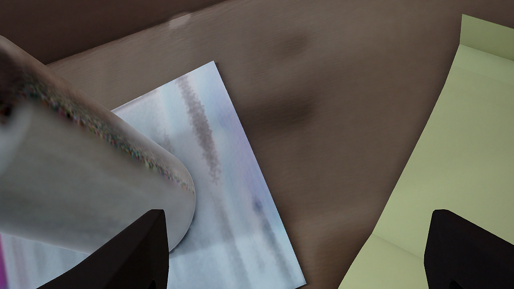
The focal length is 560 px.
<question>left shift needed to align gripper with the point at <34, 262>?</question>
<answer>yes</answer>
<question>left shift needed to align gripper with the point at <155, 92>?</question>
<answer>yes</answer>
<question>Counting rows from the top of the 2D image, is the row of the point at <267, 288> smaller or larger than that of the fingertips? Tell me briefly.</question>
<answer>The row number is larger for the point at <267, 288>.</answer>
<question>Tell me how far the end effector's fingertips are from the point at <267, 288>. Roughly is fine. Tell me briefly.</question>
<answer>Estimated at 7 inches.</answer>
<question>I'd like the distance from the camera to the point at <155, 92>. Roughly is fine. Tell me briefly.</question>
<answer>Close to 13 inches.</answer>
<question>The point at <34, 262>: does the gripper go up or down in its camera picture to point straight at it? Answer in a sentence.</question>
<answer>Shift down.</answer>
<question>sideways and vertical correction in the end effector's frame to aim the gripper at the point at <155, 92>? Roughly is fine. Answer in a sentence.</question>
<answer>It's 3 inches to the left and 3 inches down in the gripper's frame.</answer>
